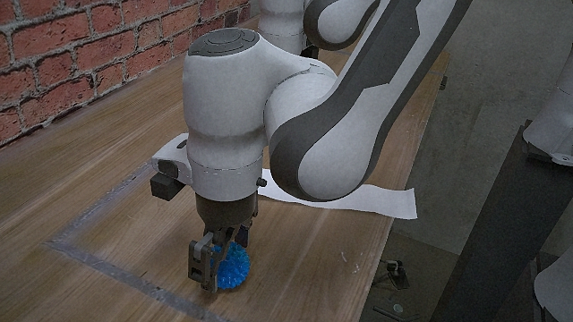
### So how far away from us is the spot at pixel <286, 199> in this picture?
769 millimetres

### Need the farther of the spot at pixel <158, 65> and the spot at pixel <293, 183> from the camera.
the spot at pixel <158, 65>

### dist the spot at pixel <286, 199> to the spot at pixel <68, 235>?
365 millimetres

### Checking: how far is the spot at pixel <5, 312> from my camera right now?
553 millimetres

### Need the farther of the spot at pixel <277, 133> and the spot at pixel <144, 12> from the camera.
the spot at pixel <144, 12>

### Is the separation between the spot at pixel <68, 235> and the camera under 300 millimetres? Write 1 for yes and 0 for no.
0

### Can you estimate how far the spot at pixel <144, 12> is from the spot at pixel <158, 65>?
159 millimetres

